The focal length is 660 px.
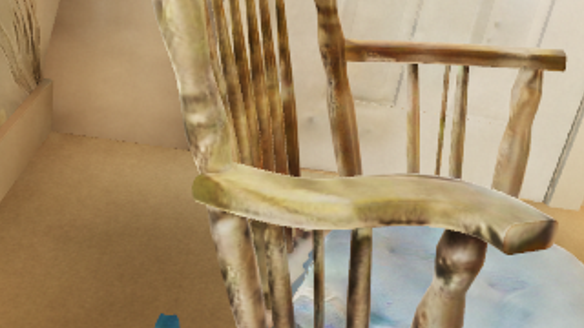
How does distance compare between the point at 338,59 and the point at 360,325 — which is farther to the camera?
the point at 338,59

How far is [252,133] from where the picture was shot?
68.1 cm

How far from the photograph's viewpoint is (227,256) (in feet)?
1.73

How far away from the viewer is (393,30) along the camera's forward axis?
165.2 cm

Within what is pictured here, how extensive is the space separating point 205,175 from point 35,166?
126.8 cm

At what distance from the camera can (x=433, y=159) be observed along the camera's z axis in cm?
183.6

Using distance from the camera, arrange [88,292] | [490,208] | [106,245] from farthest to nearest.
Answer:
[106,245], [88,292], [490,208]

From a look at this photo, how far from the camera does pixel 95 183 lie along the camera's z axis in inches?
63.58

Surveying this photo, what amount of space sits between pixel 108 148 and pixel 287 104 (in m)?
1.07

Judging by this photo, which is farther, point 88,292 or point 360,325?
point 88,292

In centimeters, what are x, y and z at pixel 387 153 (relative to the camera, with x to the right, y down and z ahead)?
(27.1, -2.8, 182.5)

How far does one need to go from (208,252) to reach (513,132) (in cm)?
82.9

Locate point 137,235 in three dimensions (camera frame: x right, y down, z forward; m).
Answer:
(-0.321, 0.150, 1.463)

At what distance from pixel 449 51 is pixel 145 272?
2.718 ft

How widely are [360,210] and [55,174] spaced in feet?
4.36

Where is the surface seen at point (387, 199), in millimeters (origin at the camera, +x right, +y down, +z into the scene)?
(63, 23, 428)

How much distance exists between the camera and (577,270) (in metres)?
0.78

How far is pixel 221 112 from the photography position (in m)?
0.47

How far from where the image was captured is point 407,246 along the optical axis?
0.77m

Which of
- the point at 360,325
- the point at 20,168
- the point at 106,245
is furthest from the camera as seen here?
the point at 20,168

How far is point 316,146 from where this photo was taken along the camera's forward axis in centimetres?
180.9

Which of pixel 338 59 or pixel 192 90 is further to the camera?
pixel 338 59

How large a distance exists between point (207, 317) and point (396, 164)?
0.78 meters
